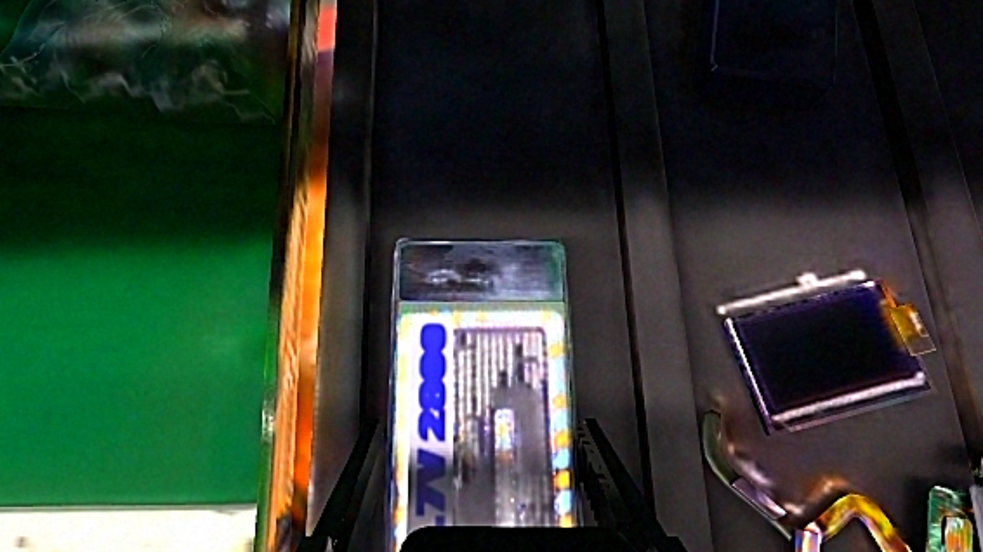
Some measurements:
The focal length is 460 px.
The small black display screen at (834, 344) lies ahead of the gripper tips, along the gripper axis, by 4.7 centimeters.
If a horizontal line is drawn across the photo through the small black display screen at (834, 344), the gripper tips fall below it.
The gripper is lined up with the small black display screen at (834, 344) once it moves 14.7 centimeters to the right and 1.5 centimeters up.
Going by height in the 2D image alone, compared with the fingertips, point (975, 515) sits lower.
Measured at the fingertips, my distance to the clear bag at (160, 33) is 32.4 centimeters.
